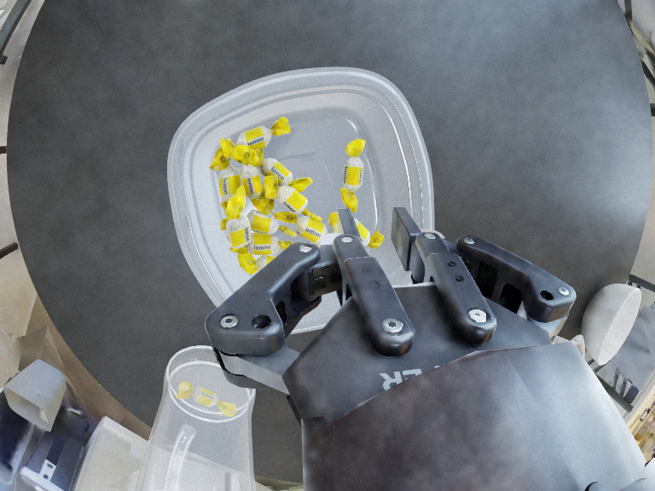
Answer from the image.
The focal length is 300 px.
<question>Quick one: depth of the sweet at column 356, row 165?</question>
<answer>22.2 centimeters</answer>
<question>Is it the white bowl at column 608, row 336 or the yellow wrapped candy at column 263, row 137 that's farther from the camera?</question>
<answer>the white bowl</answer>
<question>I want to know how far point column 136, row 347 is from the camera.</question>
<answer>24.6 centimeters</answer>
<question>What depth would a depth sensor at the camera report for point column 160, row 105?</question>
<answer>19.2 centimeters</answer>
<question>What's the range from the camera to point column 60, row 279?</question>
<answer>20.8 centimeters</answer>
